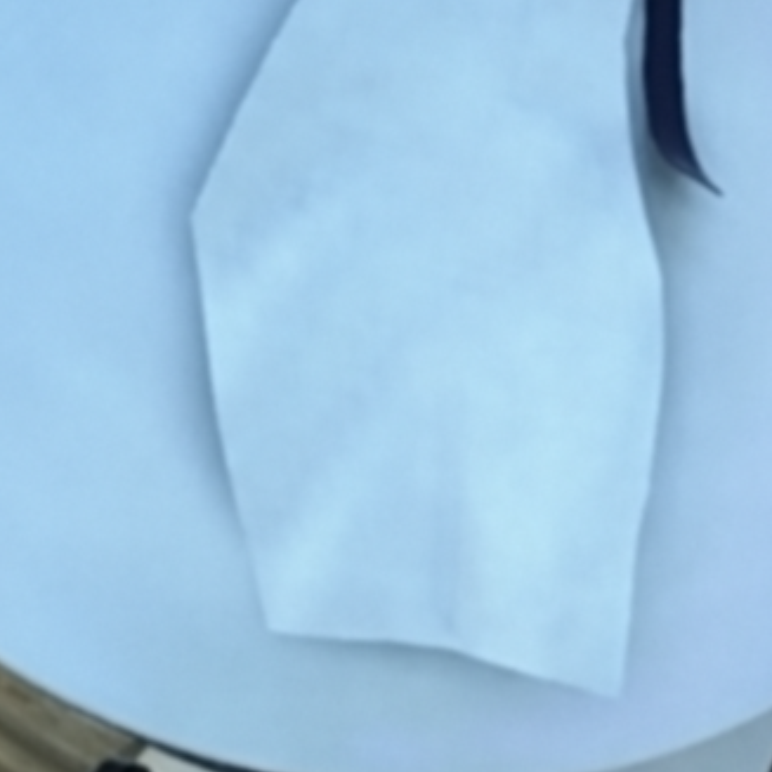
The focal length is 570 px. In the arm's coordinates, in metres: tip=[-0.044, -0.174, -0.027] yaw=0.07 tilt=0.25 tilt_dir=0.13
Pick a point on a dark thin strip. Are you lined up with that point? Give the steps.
Dark thin strip: at (664, 83)
Spot straight below the gripper: (413, 643)
Gap right in the image ≈ 0.061 m
Gap up in the image ≈ 0.120 m
Image right, in the arm's axes = (cos(yaw), sin(yaw)) = (cos(0.07), sin(0.07)) = (0.998, 0.070)
Image up, in the arm's axes = (-sin(yaw), cos(yaw)) = (-0.070, 0.998)
Move = gap right × image right + gap up × image up = 0.061 × (0.998, 0.070) + 0.120 × (-0.070, 0.998) = (0.052, 0.124) m
Target = tip + move = (-0.044, -0.174) + (0.052, 0.124) = (0.008, -0.050) m
Length of the move = √(0.052² + 0.124²) = 0.134 m
Lined up (within 0.02 m)? 0.134 ≥ 0.02, so no
